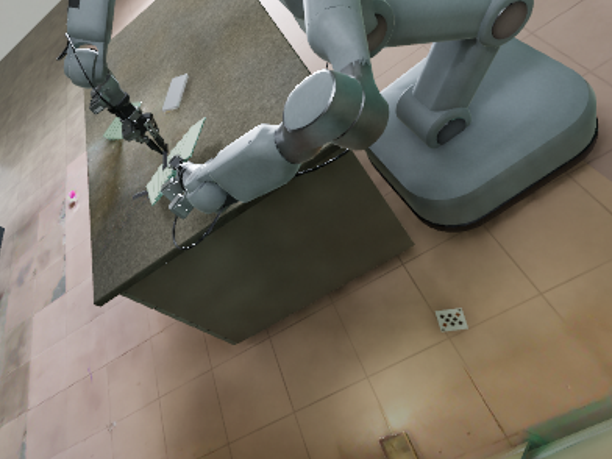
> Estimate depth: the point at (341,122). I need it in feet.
2.0 feet
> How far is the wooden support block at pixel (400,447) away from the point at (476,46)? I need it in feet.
3.8 feet
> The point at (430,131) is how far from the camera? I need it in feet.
4.7 feet
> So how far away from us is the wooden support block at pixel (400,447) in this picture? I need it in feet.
4.7 feet
